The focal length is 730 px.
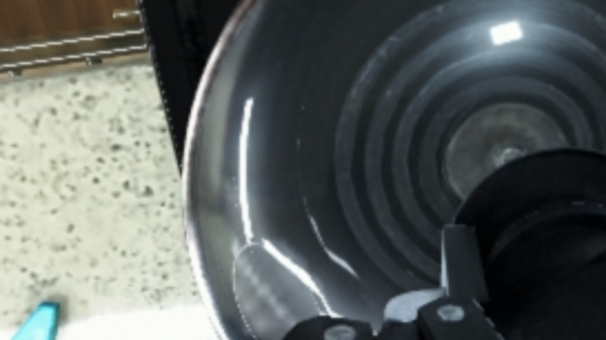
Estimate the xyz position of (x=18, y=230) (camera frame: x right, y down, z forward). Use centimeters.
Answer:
(-14.5, 3.1, 42.2)

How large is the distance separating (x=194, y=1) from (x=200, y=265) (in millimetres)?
145

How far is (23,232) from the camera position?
42.2cm

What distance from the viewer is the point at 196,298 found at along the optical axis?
41.8cm

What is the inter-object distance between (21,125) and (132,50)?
0.306ft

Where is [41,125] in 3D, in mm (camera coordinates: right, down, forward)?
(-129, -23, 400)

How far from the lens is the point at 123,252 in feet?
1.364

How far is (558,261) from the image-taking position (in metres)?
0.139

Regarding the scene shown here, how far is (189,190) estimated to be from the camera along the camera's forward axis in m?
0.200

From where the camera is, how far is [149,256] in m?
0.414

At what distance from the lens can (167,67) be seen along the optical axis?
0.317m

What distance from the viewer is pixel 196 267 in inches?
8.16

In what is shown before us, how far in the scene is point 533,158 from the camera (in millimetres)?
157

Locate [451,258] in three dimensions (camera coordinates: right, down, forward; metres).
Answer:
(0.030, 0.018, 0.145)
